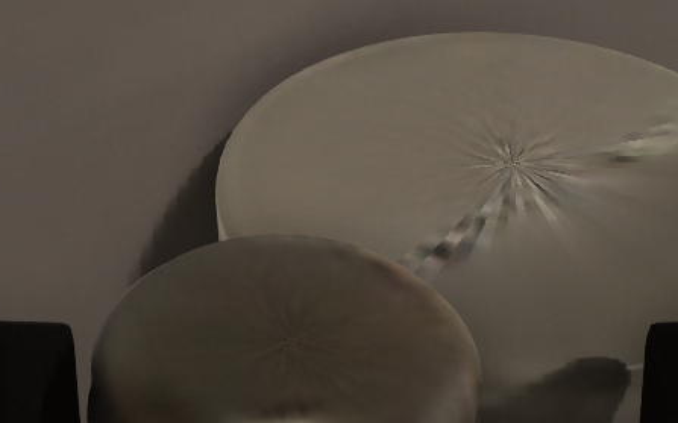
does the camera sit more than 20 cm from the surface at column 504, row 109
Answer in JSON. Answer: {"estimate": false}
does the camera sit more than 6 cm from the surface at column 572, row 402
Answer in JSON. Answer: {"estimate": true}
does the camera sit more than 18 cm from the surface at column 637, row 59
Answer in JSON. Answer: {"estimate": false}
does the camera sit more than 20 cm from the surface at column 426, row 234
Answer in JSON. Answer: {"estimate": false}
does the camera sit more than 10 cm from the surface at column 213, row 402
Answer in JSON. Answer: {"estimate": false}
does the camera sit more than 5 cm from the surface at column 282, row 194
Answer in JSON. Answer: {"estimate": true}
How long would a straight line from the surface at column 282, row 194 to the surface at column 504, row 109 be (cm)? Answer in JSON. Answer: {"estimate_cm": 3.0}
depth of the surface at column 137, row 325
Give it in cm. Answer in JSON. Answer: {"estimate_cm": 7.0}
